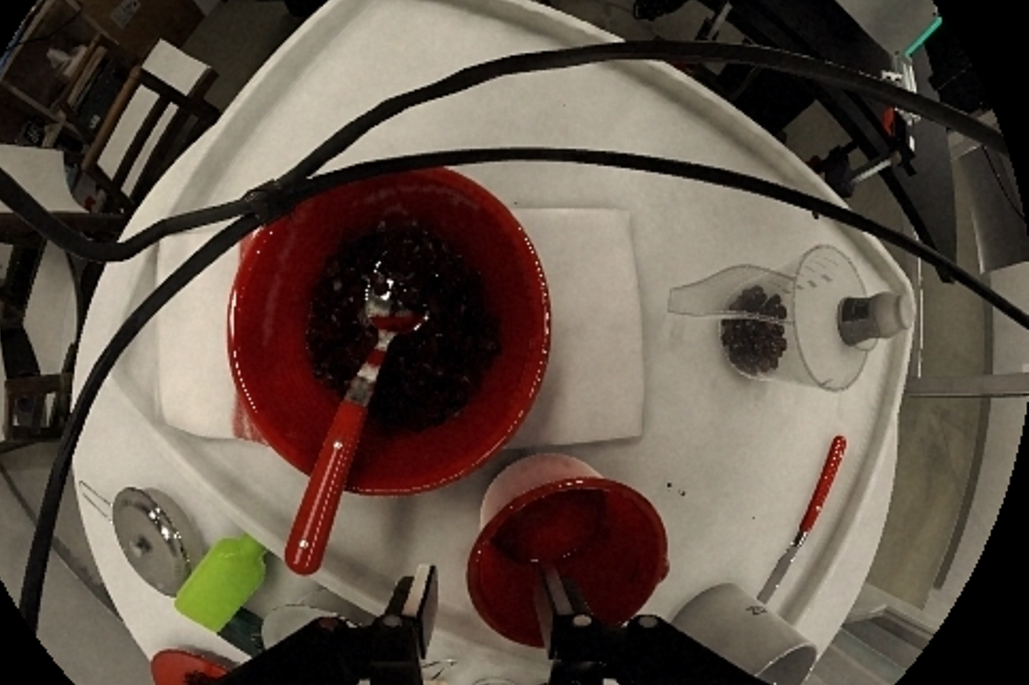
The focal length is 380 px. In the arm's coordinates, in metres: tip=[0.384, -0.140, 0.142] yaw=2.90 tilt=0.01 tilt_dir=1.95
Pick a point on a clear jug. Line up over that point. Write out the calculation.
Clear jug: pixel (774, 326)
Going straight down, the gripper lands at: (485, 509)
Offset right in the image ≈ 0.152 m
Offset up in the image ≈ 0.105 m
Image right, in the arm's axes = (cos(yaw), sin(yaw)) = (cos(2.90), sin(2.90)) = (-0.971, 0.239)
Image up, in the arm's axes = (-sin(yaw), cos(yaw)) = (-0.239, -0.971)
Move = offset right · image right + offset up · image up = 0.152 · (-0.971, 0.239) + 0.105 · (-0.239, -0.971) = (-0.173, -0.066) m
Goal = tip + move = (0.384, -0.140) + (-0.173, -0.066) = (0.211, -0.206) m
Distance to move = √((-0.173)² + (-0.066)²) = 0.185 m
Lined up already (within 0.02 m)? 0.185 ≥ 0.02, so no
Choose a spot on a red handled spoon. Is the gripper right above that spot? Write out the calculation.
Red handled spoon: pixel (317, 496)
Going straight down, the gripper lands at: (485, 509)
Offset right in the image ≈ -0.074 m
Offset up in the image ≈ 0.030 m
Image right, in the arm's axes = (cos(yaw), sin(yaw)) = (cos(2.90), sin(2.90)) = (-0.971, 0.239)
Image up, in the arm's axes = (-sin(yaw), cos(yaw)) = (-0.239, -0.971)
Move = offset right · image right + offset up · image up = -0.074 · (-0.971, 0.239) + 0.030 · (-0.239, -0.971) = (0.065, -0.047) m
Goal = tip + move = (0.384, -0.140) + (0.065, -0.047) = (0.449, -0.187) m
Distance to move = √(0.065² + (-0.047)²) = 0.080 m
Lined up (within 0.02 m)? 0.080 ≥ 0.02, so no
